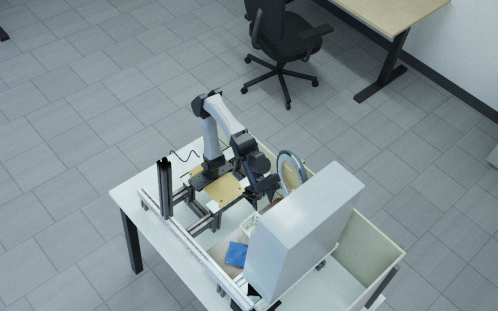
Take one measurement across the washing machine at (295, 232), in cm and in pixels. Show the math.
True size ≈ 56.7 cm
Endpoints: (244, 278), (357, 178)
Apparent size = sqrt((357 - 244)^2 + (278 - 178)^2) = 151 px
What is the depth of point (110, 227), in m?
2.943
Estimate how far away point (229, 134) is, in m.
1.657
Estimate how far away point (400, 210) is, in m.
3.238
